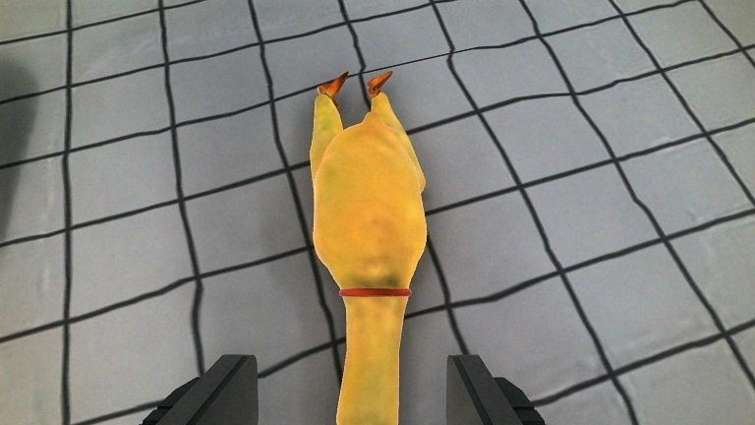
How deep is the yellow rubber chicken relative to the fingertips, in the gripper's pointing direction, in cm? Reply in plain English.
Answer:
Close to 3.3 cm.
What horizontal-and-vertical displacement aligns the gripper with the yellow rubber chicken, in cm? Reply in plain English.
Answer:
Roughly 0.7 cm to the right and 2.8 cm up.
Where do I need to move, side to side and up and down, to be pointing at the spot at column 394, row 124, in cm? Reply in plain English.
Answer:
That's 1.4 cm to the right and 7.7 cm up.
